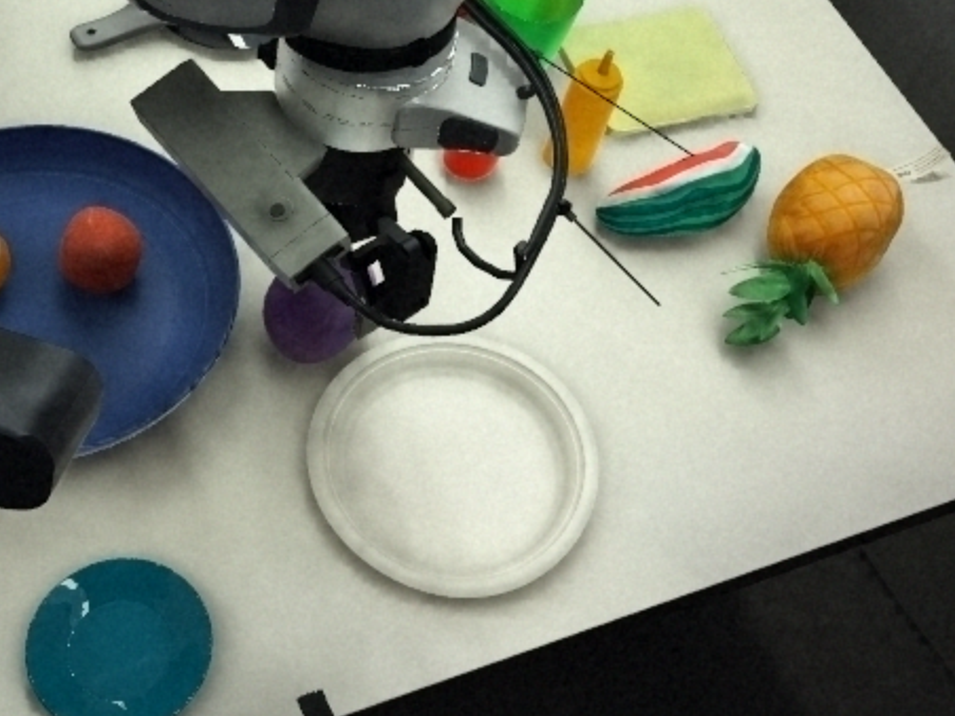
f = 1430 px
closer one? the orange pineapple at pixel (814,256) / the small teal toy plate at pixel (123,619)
the small teal toy plate

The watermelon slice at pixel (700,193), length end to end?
121 mm

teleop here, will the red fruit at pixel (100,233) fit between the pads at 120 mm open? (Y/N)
Y

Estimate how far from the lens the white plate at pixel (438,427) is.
893 mm

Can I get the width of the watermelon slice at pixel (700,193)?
52 mm

